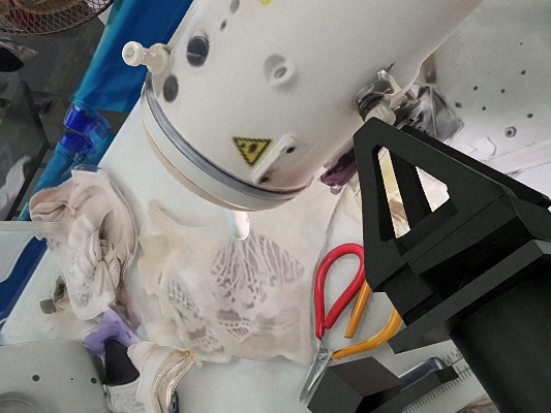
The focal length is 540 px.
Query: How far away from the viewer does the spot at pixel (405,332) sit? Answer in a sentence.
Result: The distance from the camera to the spot at pixel (405,332) is 20.2 cm.
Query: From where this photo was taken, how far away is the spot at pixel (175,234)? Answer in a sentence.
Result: Measured from the camera, the spot at pixel (175,234) is 65.7 cm away.
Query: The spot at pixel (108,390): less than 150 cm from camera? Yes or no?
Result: Yes.
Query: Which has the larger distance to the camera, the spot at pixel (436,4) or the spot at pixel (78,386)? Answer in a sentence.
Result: For the spot at pixel (436,4) versus the spot at pixel (78,386), the deeper object is the spot at pixel (78,386).
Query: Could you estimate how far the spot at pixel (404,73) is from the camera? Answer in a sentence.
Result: The spot at pixel (404,73) is at a depth of 28.9 cm.
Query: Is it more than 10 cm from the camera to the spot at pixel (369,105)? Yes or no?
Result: Yes.
